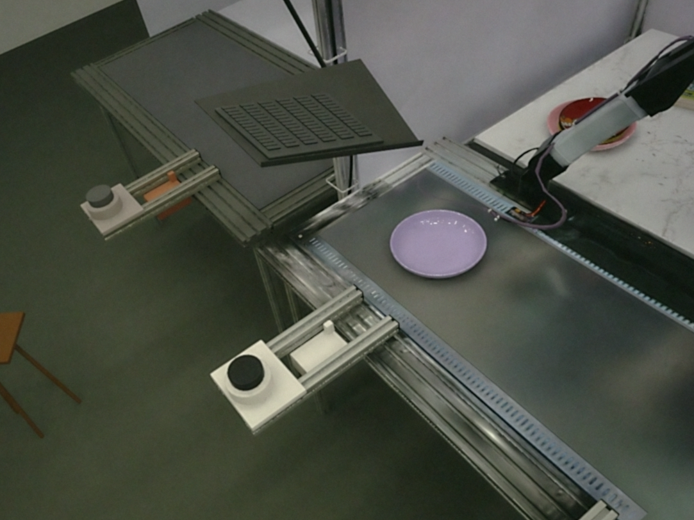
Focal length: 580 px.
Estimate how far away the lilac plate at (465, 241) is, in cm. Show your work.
Real span ≈ 20.0 cm
Edge pixels: (390, 243), (486, 243)
Span in pixels = 486 − 390 = 96 px
Depth = focal length × real span / span in pixels = 580 × 20.0 / 96 = 120.8 cm
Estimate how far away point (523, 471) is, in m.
0.939
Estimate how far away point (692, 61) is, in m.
0.906
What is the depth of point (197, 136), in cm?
172.3
